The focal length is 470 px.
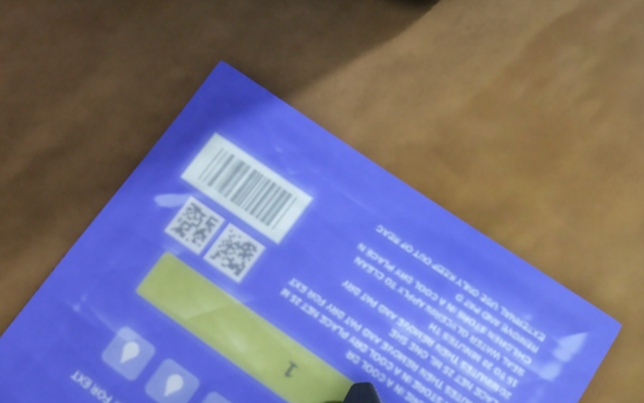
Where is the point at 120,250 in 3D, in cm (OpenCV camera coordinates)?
(-4.8, 1.3, 12.4)

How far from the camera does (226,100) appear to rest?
0.129m

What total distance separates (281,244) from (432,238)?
38 millimetres

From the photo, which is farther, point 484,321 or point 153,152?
point 153,152

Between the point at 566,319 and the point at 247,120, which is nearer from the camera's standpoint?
the point at 566,319

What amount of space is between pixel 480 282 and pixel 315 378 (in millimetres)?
46

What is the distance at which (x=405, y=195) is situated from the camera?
11.9 centimetres

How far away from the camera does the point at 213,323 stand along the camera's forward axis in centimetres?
11.5

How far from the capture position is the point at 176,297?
11.8cm

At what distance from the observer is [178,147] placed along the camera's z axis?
129 millimetres

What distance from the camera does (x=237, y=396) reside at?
0.361 feet

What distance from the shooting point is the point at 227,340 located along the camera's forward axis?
0.373 feet

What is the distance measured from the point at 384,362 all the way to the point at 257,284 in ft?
0.118

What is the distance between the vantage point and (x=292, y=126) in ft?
0.413

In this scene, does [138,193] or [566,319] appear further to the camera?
[138,193]

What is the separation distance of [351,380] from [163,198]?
0.065 meters

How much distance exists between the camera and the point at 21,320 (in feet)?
0.406

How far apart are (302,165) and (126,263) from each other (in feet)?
0.160

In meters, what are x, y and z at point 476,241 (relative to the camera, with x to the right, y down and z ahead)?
(0.039, 0.010, 0.113)

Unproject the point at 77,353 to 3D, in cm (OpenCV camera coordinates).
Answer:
(-5.6, 3.6, 11.8)
